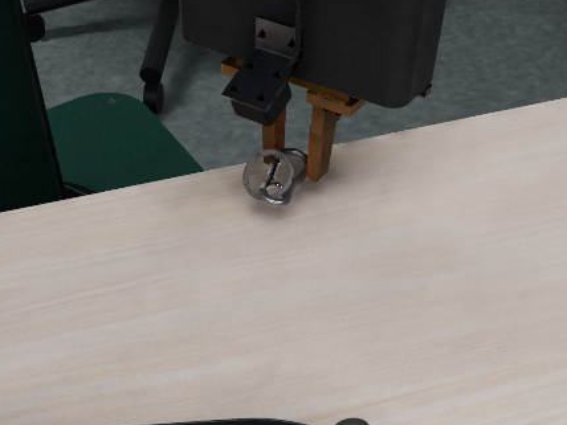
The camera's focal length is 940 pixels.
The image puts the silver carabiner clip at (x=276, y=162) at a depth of 54.7 cm.
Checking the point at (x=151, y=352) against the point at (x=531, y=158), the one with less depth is the point at (x=151, y=352).
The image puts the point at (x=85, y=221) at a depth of 54.3 cm.
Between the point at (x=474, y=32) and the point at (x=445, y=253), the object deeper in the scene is the point at (x=474, y=32).
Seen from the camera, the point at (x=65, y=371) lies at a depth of 46.4 cm.
